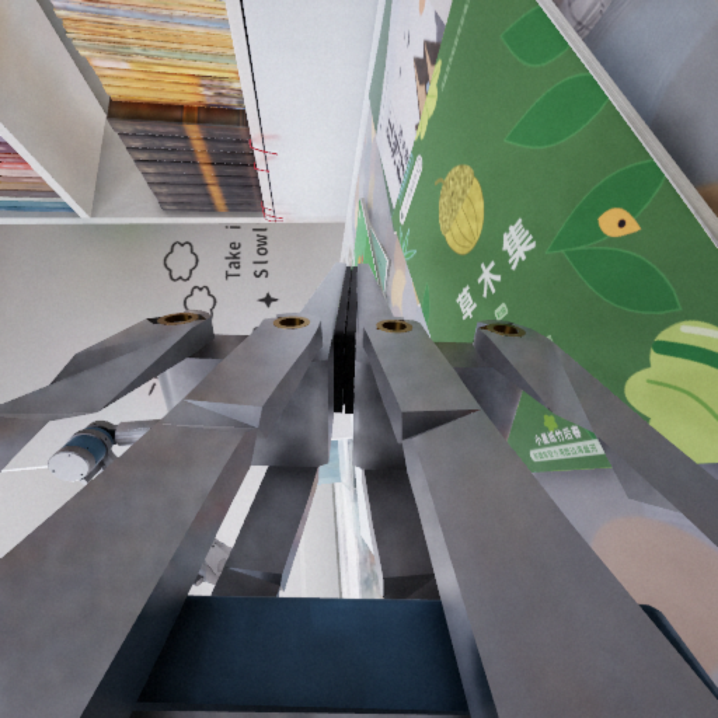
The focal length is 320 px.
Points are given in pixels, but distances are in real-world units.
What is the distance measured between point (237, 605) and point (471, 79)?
8.26 inches

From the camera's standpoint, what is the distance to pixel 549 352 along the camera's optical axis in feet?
0.153

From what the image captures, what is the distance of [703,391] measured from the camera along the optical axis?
0.085 meters

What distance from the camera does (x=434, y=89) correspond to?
0.187 m

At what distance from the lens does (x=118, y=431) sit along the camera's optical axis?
1.973ft

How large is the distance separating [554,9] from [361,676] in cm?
18.3

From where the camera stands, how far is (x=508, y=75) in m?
0.132

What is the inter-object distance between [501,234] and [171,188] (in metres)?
0.758

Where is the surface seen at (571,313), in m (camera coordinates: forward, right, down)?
(0.122, 0.080, -0.017)

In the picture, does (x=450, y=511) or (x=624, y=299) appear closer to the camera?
(x=450, y=511)

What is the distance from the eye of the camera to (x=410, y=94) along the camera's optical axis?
0.250 m

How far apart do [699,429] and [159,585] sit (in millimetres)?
125

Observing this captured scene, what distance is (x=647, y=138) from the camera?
0.091 meters

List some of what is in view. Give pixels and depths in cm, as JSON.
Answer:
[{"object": "shelved book", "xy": [157, 124], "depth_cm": 54.8}, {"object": "shelf book", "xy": [150, 94], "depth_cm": 53.2}]

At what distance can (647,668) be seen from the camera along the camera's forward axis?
1.4 cm

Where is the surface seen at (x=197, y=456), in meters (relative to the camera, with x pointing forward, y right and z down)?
(0.025, -0.013, 0.008)

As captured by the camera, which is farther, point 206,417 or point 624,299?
point 624,299

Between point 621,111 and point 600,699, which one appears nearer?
point 600,699
